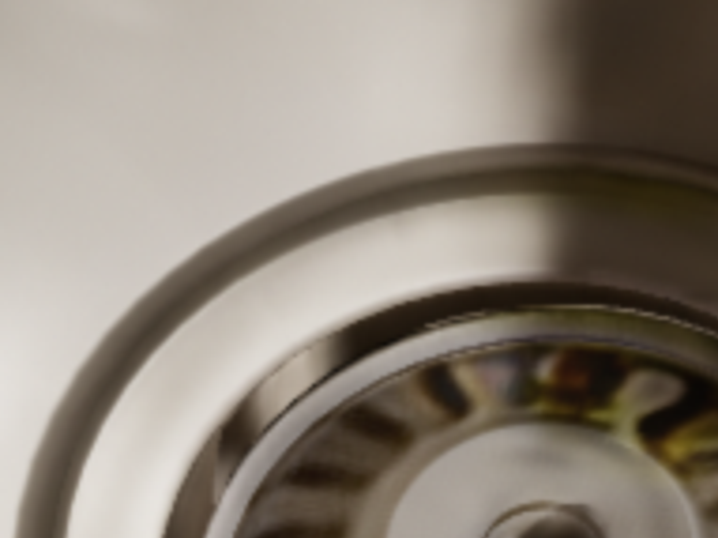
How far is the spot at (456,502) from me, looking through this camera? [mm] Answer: 137 mm
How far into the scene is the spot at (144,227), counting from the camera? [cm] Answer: 10.6 cm
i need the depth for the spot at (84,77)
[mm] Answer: 99 mm
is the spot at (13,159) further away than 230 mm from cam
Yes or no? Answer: no
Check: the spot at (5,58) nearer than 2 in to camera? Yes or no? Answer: no
